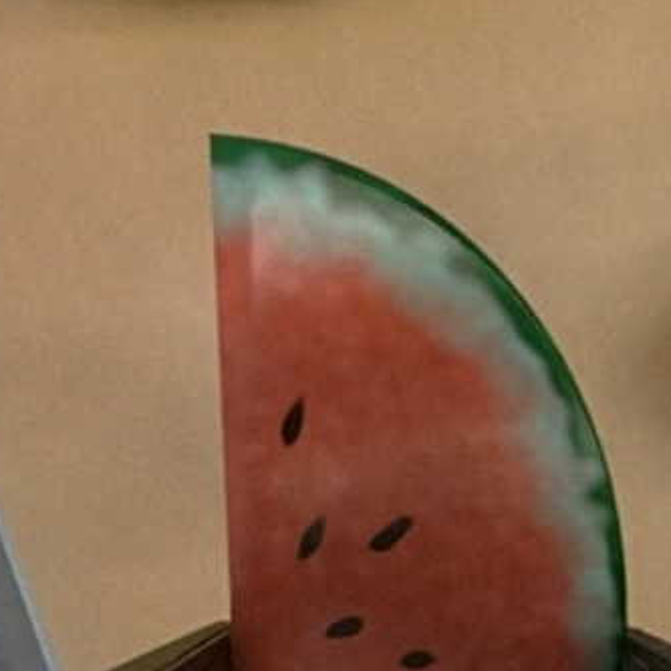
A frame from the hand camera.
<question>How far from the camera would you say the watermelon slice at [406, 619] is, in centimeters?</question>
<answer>9.4cm</answer>
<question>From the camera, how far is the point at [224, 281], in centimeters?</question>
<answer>9.2cm</answer>
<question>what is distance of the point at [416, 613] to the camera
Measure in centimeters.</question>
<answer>9.4cm</answer>
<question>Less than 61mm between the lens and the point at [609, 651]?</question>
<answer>no</answer>
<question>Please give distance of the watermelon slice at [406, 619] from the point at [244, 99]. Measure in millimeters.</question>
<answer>200mm</answer>
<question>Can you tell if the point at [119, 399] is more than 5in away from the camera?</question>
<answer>yes</answer>
